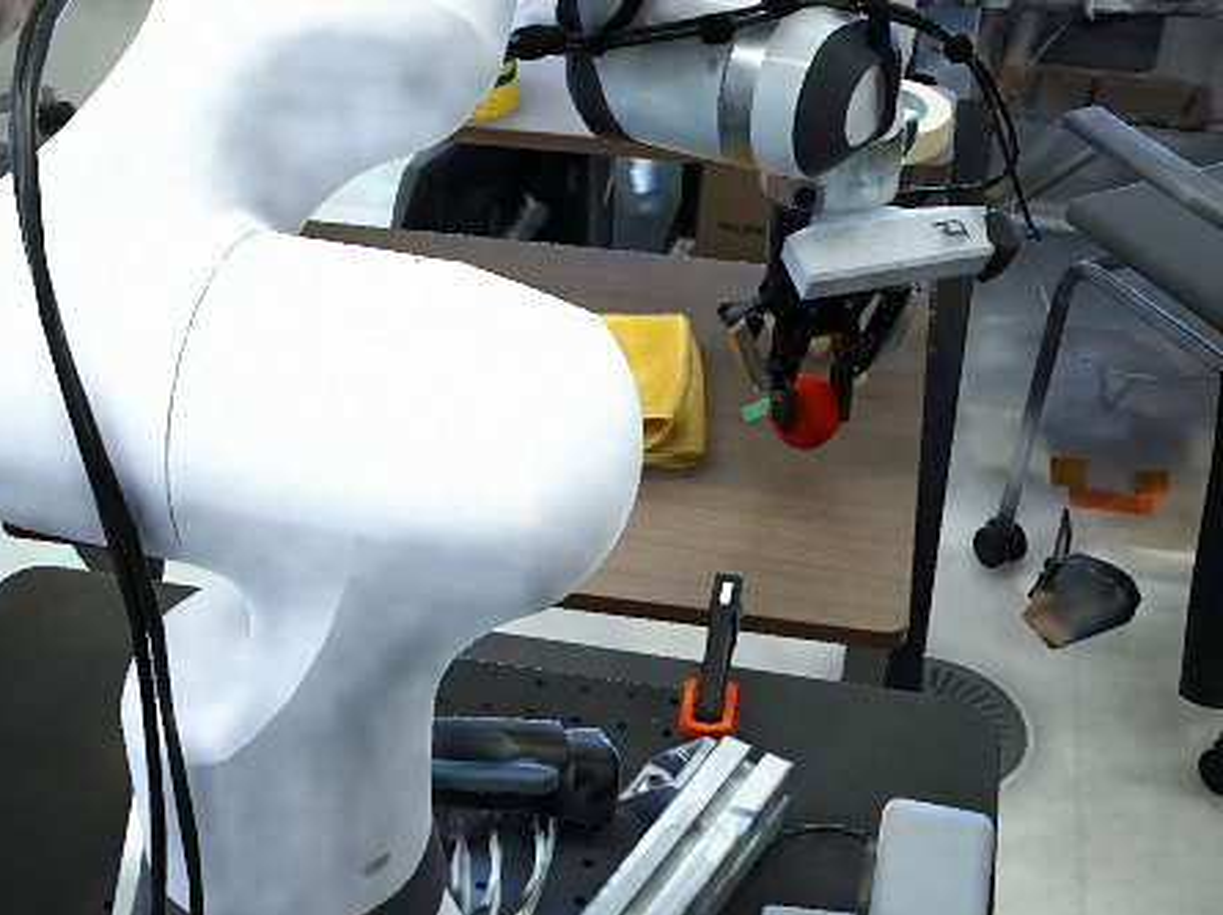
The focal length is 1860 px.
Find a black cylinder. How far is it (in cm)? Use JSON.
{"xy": [542, 762], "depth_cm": 92.9}
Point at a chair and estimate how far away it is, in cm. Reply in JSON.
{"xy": [1174, 234], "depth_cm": 204.4}
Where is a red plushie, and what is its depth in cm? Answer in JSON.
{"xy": [814, 421], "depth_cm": 127.8}
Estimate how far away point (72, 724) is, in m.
1.034
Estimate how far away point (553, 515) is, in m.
0.533
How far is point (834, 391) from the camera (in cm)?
128.9
